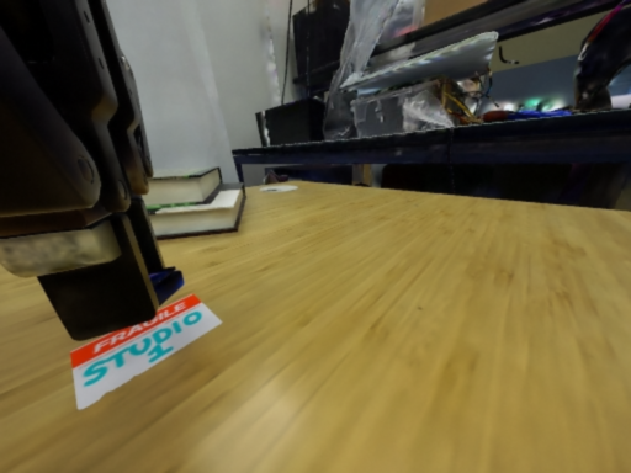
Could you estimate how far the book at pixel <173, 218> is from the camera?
21 centimeters.
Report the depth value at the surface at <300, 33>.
131 centimeters.
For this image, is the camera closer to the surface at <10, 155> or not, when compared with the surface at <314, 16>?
Yes.
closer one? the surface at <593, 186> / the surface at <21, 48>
The surface at <21, 48>.
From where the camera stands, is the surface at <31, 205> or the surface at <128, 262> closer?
The surface at <31, 205>.
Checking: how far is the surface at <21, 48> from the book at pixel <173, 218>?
19 centimeters.
